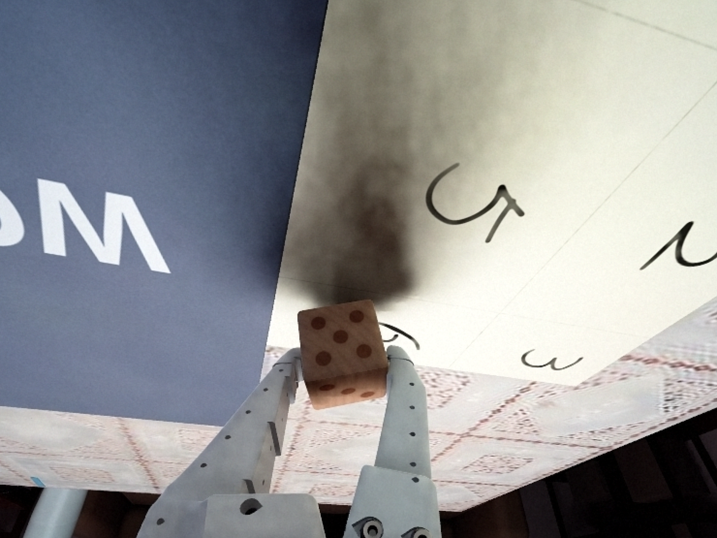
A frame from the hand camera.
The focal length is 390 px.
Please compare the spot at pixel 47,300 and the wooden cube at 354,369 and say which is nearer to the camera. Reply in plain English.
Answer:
It looks like the wooden cube at 354,369 is nearer.
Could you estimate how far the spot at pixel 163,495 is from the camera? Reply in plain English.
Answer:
The spot at pixel 163,495 sits about 9.3 cm away.
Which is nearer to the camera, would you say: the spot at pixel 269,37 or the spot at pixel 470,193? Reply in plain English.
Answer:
The spot at pixel 269,37, it seems.
